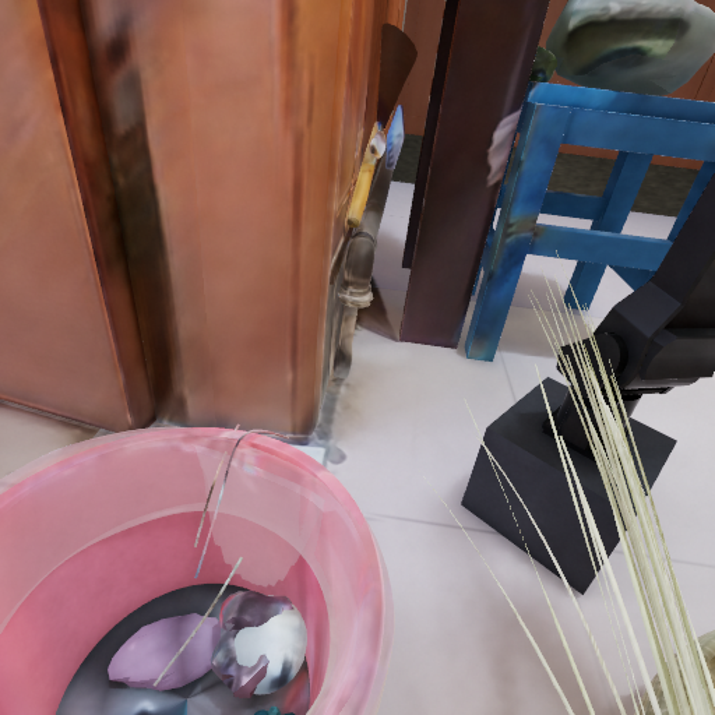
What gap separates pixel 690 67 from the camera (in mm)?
563

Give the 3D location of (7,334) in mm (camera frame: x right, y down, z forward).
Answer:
(-392, -26, 504)

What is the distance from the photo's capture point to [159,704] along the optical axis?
297mm

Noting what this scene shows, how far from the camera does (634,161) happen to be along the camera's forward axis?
32.74 inches

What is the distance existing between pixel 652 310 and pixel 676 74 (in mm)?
439

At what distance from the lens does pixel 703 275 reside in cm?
30.7

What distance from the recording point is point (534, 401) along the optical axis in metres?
0.488

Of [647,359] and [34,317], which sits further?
[34,317]

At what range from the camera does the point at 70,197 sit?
1.275ft

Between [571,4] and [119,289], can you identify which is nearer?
[119,289]

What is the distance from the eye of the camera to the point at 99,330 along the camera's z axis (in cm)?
46.2

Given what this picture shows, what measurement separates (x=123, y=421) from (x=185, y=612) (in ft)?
0.853

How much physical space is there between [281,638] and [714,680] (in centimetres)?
31.4

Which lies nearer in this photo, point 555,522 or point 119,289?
point 555,522

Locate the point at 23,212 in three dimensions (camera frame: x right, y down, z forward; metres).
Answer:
(-0.305, -0.132, 0.410)

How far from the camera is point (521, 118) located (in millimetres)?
654

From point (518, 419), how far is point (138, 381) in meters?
0.421

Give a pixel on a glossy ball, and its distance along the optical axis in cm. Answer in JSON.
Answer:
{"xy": [275, 641], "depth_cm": 29.0}
